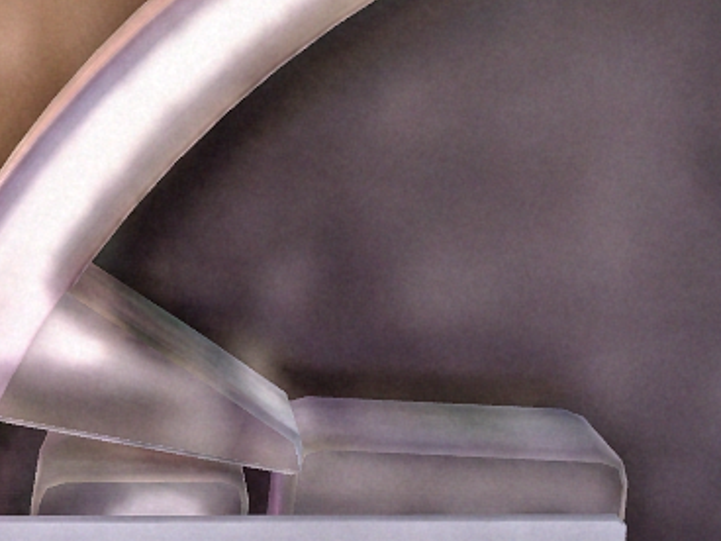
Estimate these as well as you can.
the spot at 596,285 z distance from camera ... 12.3 cm
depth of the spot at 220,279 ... 12.0 cm
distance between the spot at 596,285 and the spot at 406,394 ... 1.6 cm
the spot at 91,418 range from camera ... 10.9 cm
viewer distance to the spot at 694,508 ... 12.8 cm
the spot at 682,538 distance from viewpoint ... 12.8 cm
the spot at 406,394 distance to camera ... 12.3 cm
